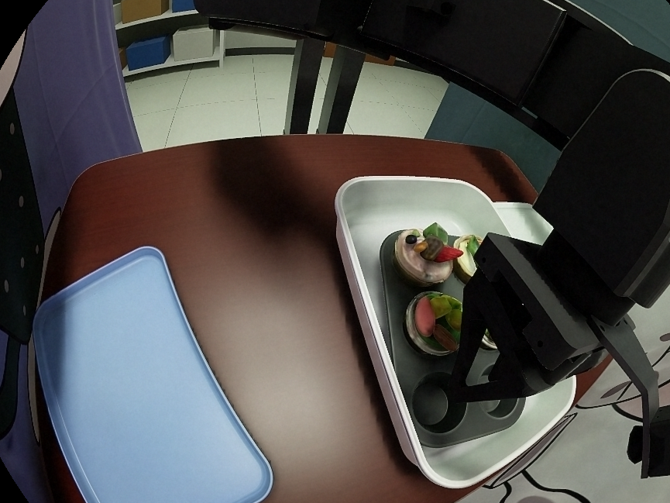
what depth is the blue tray at (128, 375) at Answer: Roughly 8.6 in.
Say which is nearer to the lens: the pink strawberry cupcake at (421, 252) or the spot at (543, 226). Answer: The pink strawberry cupcake at (421, 252), it seems.
Give the 3D distance separating the blue tray at (128, 375) and the spot at (258, 329). Answer: It's about 6.2 in.
ok so the spot at (290, 192) and the spot at (258, 329), which one is further away from the camera in this shot Answer: That's the spot at (290, 192).
whether the spot at (223, 124) is farther from the viewer than the spot at (295, 262) Answer: Yes.
checking depth order, the spot at (479, 364) or the spot at (538, 373) nearer the camera? Answer: The spot at (538, 373) is nearer.
Estimate the real-world distance between the pink strawberry cupcake at (421, 252) and the spot at (290, 192). Answer: Somewhere around 8.1 in.
